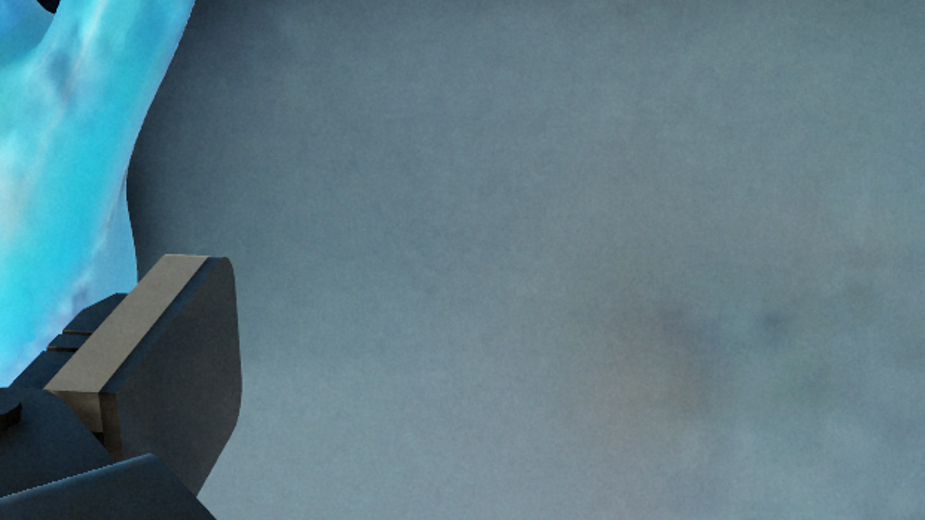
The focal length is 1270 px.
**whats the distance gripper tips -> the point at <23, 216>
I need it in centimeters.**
roughly 10.5 centimeters

